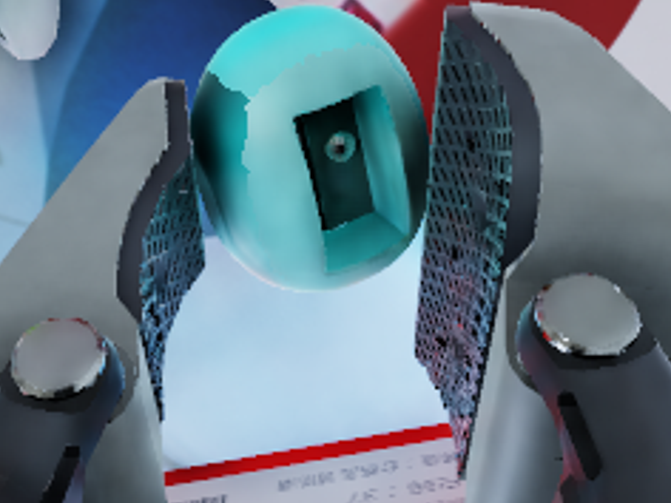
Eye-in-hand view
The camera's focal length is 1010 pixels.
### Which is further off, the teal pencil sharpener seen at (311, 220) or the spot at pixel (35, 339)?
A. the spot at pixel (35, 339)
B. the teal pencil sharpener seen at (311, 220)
B.

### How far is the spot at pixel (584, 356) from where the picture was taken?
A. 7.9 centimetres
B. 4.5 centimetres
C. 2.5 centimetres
A.

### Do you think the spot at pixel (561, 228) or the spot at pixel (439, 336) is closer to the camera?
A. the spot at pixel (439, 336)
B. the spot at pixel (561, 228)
B.

